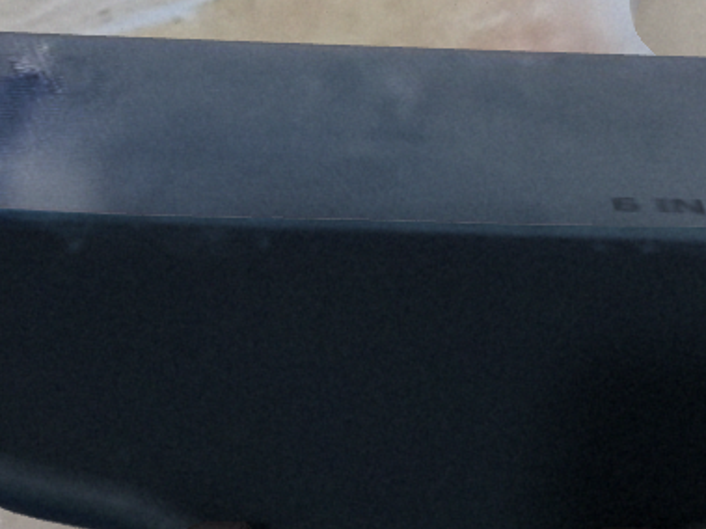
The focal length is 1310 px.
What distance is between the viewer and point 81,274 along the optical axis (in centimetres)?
20.1

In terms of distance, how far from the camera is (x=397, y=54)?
0.830ft

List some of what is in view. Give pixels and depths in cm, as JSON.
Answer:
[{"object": "black scraper", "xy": [256, 207], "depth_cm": 21.9}]

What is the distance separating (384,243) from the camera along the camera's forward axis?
0.690 feet

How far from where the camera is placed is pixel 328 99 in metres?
0.24

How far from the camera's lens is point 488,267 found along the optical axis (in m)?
0.21

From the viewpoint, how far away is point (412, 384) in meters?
0.19

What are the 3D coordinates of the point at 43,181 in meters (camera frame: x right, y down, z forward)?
(-0.051, -0.014, 0.221)

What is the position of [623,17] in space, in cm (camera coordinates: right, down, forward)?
(6.5, -5.9, 31.4)

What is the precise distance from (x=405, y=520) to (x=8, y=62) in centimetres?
12.3

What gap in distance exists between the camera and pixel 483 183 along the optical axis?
228 millimetres

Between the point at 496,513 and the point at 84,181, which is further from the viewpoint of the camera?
the point at 84,181

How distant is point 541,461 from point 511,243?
0.148 feet

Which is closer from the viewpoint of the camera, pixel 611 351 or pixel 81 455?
pixel 81 455

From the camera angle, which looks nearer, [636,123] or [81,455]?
[81,455]

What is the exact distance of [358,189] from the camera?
0.22 meters

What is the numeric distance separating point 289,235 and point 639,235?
0.189 ft

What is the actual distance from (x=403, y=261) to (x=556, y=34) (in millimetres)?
131
